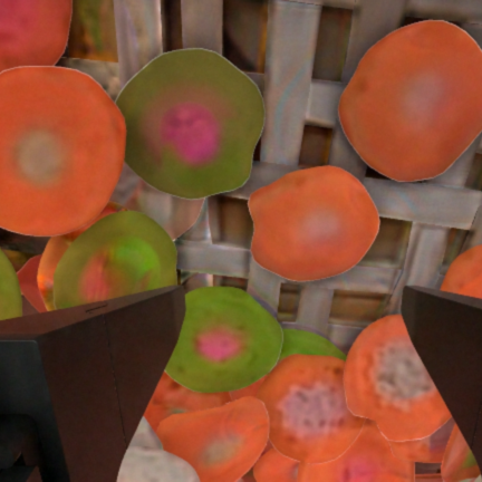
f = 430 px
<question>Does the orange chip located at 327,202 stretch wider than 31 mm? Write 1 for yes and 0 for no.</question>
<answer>1</answer>
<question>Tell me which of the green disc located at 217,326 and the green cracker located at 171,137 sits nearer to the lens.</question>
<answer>green cracker</answer>
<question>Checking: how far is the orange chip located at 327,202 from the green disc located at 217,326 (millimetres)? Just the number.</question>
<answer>84</answer>
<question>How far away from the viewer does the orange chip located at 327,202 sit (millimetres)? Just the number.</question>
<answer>195</answer>
